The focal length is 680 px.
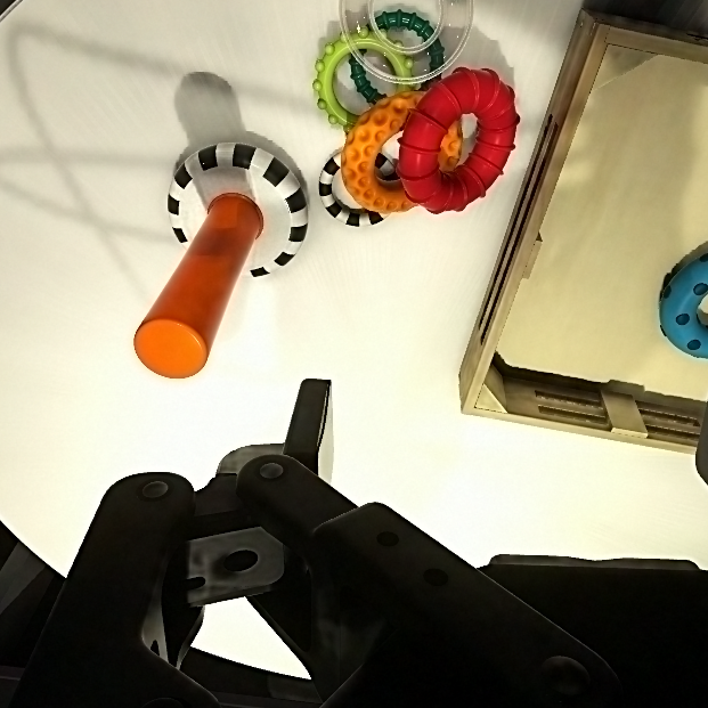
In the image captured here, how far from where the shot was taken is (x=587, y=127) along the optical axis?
470 mm

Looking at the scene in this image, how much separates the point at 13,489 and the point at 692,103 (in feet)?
2.404

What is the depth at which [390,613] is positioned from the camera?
0.277ft

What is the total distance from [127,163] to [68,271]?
0.118 m

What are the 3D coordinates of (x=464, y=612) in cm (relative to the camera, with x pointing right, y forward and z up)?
(1.3, 7.9, -3.0)

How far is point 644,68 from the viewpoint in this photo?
17.54 inches

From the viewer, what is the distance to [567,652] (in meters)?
0.074

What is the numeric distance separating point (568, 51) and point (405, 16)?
10.8cm

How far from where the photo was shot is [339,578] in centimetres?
9.3

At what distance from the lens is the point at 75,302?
0.590 m

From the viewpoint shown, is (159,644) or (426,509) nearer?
(159,644)

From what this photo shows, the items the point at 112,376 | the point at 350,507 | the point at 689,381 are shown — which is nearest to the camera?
the point at 350,507

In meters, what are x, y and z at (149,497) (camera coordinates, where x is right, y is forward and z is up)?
(-0.033, 0.109, -0.023)

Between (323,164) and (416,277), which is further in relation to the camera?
(416,277)

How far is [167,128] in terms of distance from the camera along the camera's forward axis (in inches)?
19.47

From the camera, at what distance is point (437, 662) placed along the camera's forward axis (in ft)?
0.258

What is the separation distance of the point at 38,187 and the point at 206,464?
309 millimetres
